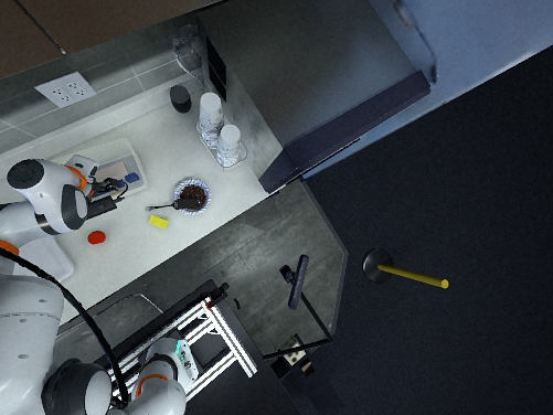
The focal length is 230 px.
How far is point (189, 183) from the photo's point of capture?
0.942 metres

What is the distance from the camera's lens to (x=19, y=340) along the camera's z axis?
33.9 cm

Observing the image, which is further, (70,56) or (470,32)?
(470,32)

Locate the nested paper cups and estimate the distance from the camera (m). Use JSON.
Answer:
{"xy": [208, 107], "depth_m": 0.674}

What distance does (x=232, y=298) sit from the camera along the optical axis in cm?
186.2

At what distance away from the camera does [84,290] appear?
84.6 cm

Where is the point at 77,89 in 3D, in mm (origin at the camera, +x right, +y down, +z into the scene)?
(-627, -370, 656)

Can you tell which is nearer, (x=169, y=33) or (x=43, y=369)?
(x=43, y=369)

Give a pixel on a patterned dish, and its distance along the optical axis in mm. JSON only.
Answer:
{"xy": [187, 182], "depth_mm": 930}

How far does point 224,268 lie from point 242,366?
2.960ft

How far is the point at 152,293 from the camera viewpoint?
1.716 metres

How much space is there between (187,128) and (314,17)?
64.2 centimetres

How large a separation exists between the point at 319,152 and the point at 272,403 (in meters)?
1.130

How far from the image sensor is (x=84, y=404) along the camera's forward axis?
0.357m

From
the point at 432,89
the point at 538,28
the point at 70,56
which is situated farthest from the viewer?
the point at 432,89

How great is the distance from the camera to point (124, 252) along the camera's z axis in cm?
88.6

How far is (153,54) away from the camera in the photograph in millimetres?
711

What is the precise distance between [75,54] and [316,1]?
731 millimetres

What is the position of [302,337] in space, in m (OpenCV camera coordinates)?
(0.201, 1.063, 1.989)
